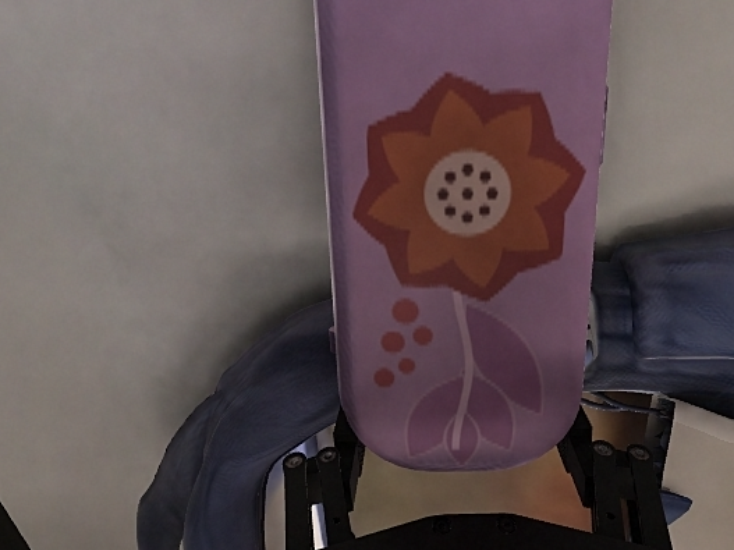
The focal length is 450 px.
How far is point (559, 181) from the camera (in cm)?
12.4
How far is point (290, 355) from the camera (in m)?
0.192
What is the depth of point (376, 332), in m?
0.135
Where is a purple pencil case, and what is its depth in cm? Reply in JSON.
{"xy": [468, 29], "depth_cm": 11.6}
